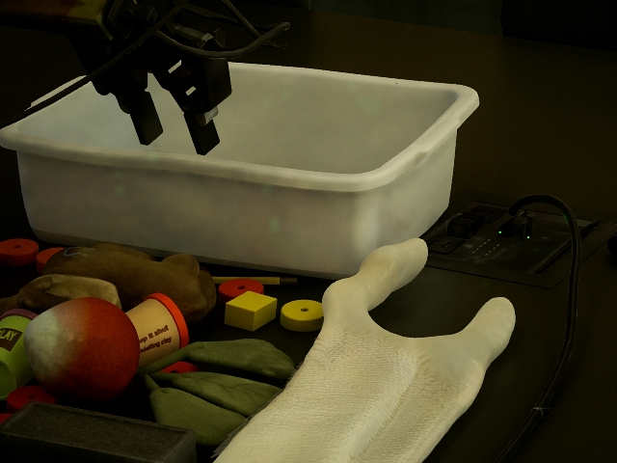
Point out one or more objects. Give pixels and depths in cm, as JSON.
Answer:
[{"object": "black cable", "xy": [573, 315], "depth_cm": 148.8}, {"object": "yellow disc", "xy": [296, 310], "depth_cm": 154.7}, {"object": "yellow block", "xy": [249, 307], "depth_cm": 153.9}]

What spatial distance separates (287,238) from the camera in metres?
1.61

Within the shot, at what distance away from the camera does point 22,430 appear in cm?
132.1

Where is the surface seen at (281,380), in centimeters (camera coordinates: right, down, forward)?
(-2.0, 10.8, 145.7)

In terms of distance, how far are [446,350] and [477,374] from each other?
0.03 meters

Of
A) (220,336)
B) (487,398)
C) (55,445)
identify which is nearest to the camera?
(55,445)

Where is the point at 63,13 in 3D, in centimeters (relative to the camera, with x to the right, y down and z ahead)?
(-16.8, -15.0, 137.4)

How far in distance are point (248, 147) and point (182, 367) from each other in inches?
17.76

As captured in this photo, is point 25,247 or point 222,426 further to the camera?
point 25,247

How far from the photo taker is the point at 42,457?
1309mm

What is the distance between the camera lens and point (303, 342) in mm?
1520

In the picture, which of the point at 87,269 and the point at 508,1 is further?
the point at 508,1

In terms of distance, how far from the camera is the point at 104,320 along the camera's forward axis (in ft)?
4.55

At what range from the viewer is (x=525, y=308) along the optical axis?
5.178ft

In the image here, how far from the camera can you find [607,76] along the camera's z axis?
2.18 m

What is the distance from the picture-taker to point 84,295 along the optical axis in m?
1.46

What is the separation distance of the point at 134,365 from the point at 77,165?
0.32 meters

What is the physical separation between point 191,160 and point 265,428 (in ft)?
1.15
